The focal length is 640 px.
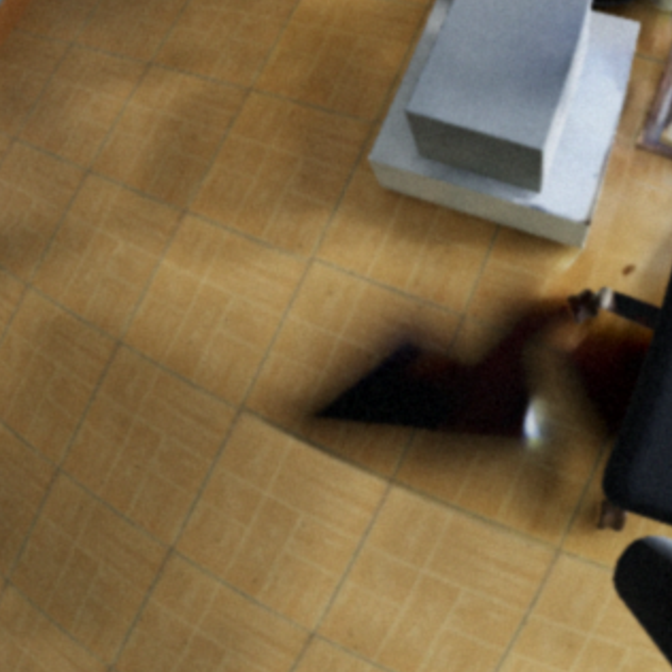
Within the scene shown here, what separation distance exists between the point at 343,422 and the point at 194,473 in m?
0.30

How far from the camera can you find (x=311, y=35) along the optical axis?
1311 millimetres

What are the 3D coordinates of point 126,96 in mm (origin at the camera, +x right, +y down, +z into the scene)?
(-510, -564, 1417)

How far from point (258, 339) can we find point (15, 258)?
2.209 feet

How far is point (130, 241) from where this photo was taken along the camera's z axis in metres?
1.33

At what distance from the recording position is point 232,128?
131.6 cm

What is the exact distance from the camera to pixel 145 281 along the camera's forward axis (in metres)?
1.30

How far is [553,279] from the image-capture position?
3.559 feet

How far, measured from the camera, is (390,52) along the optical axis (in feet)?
4.11

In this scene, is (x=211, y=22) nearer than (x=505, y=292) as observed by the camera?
No

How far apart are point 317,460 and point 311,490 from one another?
0.06 meters

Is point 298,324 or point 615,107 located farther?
point 298,324

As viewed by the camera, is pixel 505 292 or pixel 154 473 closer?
pixel 505 292

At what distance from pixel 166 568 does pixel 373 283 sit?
0.67 meters

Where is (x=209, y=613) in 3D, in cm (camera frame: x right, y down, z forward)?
(-22.3, 53.2, 113.1)

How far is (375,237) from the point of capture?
46.71 inches

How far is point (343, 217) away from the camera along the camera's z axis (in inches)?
47.65

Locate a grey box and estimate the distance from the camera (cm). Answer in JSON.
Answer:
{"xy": [515, 88], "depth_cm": 86.6}
